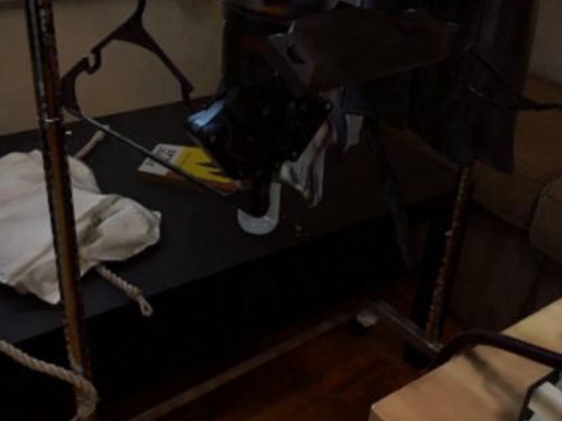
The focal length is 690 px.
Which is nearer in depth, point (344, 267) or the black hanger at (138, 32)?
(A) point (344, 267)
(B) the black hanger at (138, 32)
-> B
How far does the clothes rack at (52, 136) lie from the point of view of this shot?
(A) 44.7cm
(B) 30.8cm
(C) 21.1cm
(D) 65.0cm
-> D
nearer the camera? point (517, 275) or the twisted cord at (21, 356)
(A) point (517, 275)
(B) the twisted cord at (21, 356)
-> B
